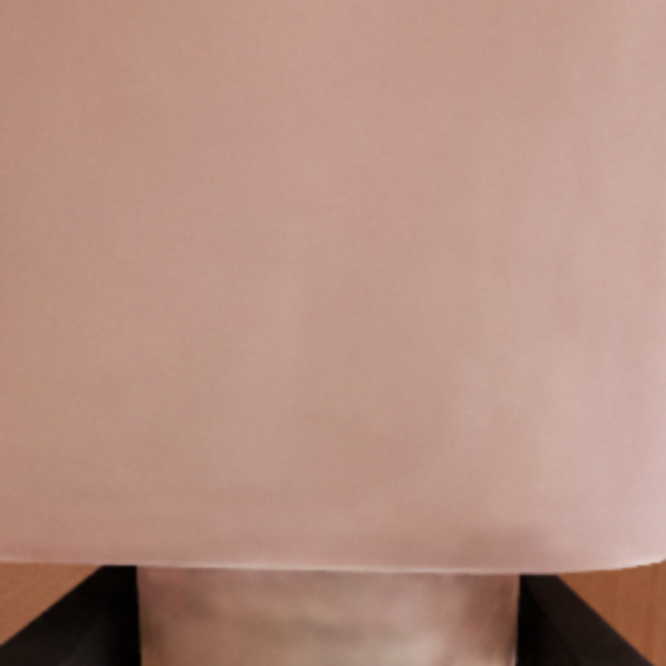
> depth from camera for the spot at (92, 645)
Somewhere near 85 millimeters.
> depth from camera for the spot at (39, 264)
Somewhere near 71 millimeters.
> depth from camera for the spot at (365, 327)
Somewhere near 70 millimeters.
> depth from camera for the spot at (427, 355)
Somewhere near 70 millimeters.
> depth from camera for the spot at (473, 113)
Somewhere near 66 millimeters.
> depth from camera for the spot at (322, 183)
Somewhere near 68 millimeters.
